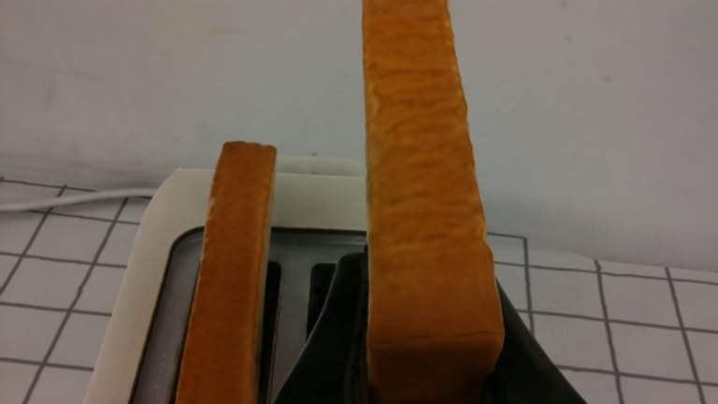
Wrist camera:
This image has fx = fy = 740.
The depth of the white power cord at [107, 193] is 52cm.
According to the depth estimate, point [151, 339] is 24cm from the camera.
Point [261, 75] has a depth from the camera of 46cm.
